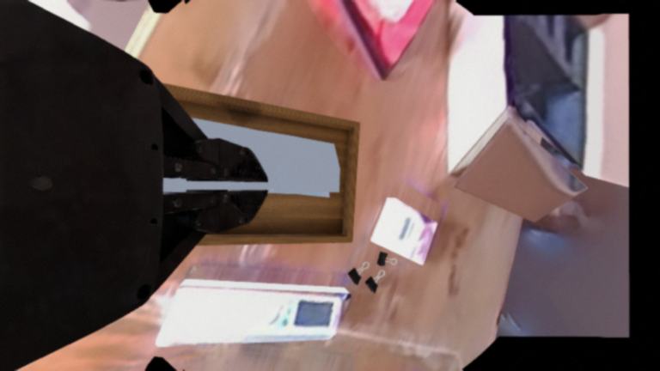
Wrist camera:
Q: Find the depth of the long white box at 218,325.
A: 23.4cm
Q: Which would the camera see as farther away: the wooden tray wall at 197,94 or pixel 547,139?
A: pixel 547,139
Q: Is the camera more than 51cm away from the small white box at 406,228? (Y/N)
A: N
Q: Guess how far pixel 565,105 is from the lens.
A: 33.8cm
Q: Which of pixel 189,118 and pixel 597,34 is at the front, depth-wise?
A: pixel 189,118
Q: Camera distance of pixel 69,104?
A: 4.9cm
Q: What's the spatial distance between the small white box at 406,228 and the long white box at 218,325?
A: 26.7cm
